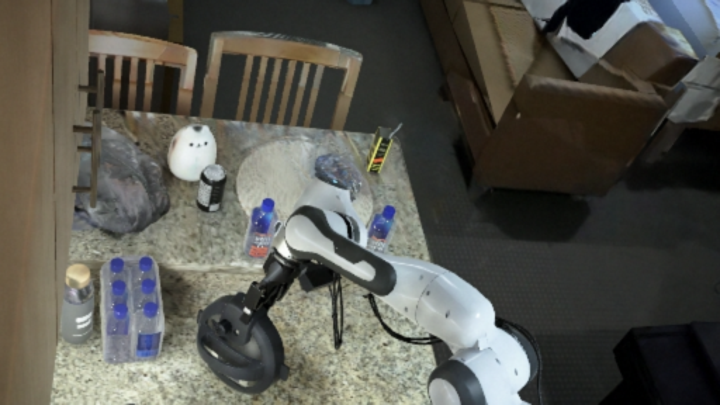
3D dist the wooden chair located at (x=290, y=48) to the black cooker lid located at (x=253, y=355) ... 4 feet
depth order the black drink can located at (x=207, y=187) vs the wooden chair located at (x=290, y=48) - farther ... the wooden chair
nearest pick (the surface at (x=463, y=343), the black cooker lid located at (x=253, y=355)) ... the surface at (x=463, y=343)
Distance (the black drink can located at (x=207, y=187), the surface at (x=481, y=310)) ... 3 feet
